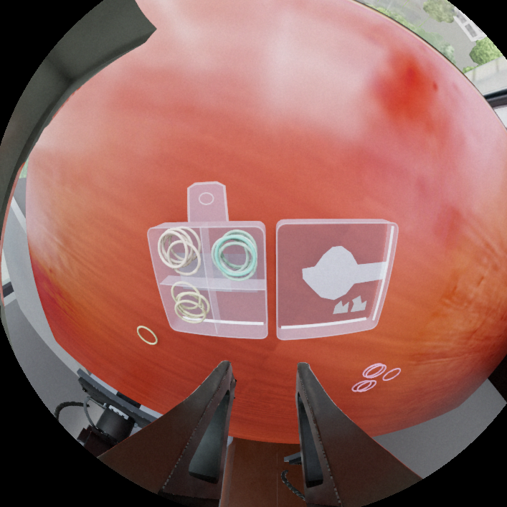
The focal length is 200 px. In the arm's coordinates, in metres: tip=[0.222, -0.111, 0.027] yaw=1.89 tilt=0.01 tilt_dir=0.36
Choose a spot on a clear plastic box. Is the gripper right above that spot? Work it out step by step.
Clear plastic box: at (322, 284)
Where the gripper would land: (267, 321)
Error right in the image ~ 0.032 m
Error up in the image ~ 0.029 m
Image right, in the arm's axes = (cos(yaw), sin(yaw)) = (cos(1.89), sin(1.89)) = (-0.314, 0.949)
Image up, in the arm's axes = (-sin(yaw), cos(yaw)) = (-0.949, -0.314)
Move = error right * image right + error up * image up = 0.032 * (-0.314, 0.949) + 0.029 * (-0.949, -0.314) = (-0.038, 0.021) m
Goal = tip + move = (0.222, -0.111) + (-0.038, 0.021) = (0.184, -0.090) m
Distance to move = sqrt((-0.038)**2 + 0.021**2) = 0.043 m
Lined up (within 0.02 m)? 0.043 >= 0.02, so no
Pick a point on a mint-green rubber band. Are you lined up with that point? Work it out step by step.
Mint-green rubber band: at (244, 274)
Where the gripper would land: (267, 321)
Error right in the image ~ -0.009 m
Error up in the image ~ 0.042 m
Image right, in the arm's axes = (cos(yaw), sin(yaw)) = (cos(1.89), sin(1.89)) = (-0.314, 0.949)
Image up, in the arm's axes = (-sin(yaw), cos(yaw)) = (-0.949, -0.314)
Move = error right * image right + error up * image up = -0.009 * (-0.314, 0.949) + 0.042 * (-0.949, -0.314) = (-0.037, -0.022) m
Goal = tip + move = (0.222, -0.111) + (-0.037, -0.022) = (0.185, -0.133) m
Distance to move = sqrt((-0.037)**2 + (-0.022)**2) = 0.043 m
Lined up (within 0.02 m)? 0.043 >= 0.02, so no
